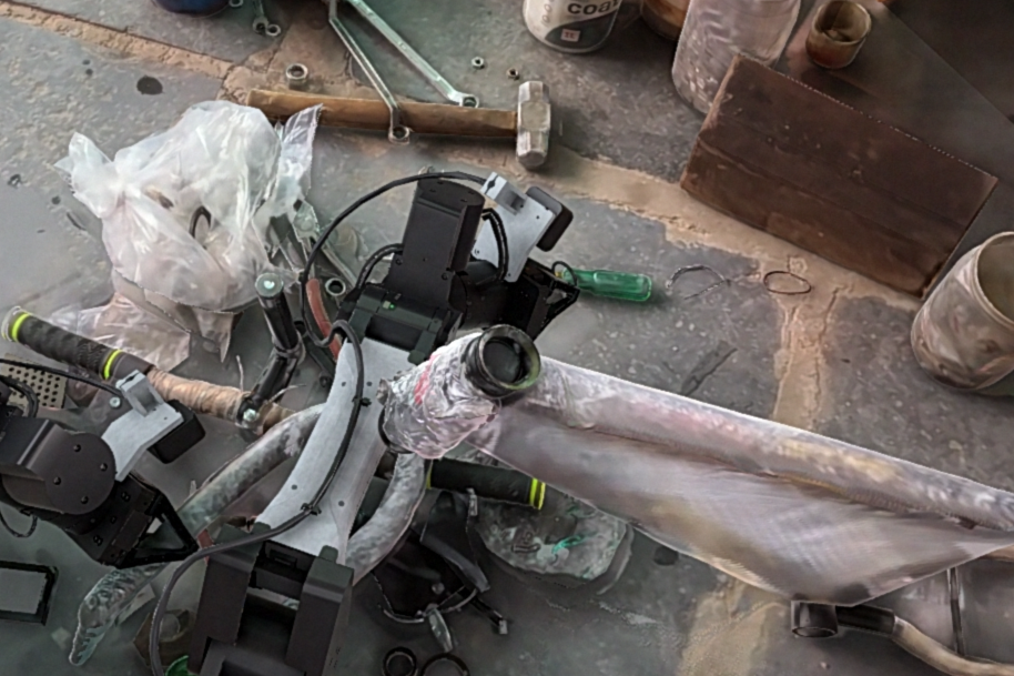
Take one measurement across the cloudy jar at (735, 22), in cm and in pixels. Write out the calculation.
True size: about 10.2 cm
Opposite edges: (689, 9), (787, 38)
Size in the image = sqrt((787 - 689)^2 + (38 - 9)^2) = 102 px
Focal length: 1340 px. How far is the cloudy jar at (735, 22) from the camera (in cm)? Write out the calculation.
Distance = focal length * true size / size in the image = 1340 * 10.2 / 102 = 134.0 cm
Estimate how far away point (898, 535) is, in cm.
96.7
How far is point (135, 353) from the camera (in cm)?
125.3
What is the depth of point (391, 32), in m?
1.454
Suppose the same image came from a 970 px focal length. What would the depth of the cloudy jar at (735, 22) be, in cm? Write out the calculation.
Distance = focal length * true size / size in the image = 970 * 10.2 / 102 = 97.0 cm
